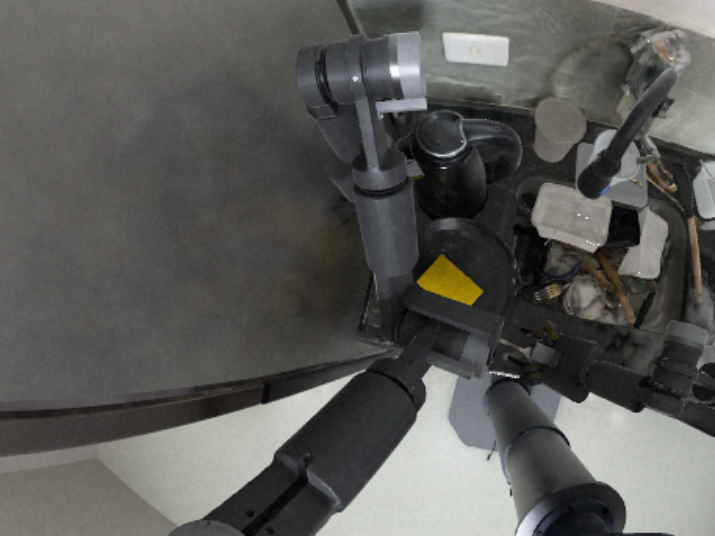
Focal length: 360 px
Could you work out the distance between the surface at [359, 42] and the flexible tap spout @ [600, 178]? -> Around 33.7 centimeters
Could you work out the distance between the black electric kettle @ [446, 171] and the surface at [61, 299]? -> Around 52.4 centimeters
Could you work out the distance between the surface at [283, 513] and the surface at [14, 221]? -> Around 28.4 centimeters
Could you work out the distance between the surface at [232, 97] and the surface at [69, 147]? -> Around 16.5 centimeters
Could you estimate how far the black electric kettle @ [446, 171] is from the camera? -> Around 54.0 centimeters
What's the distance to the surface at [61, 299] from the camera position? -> Around 17.3 centimeters
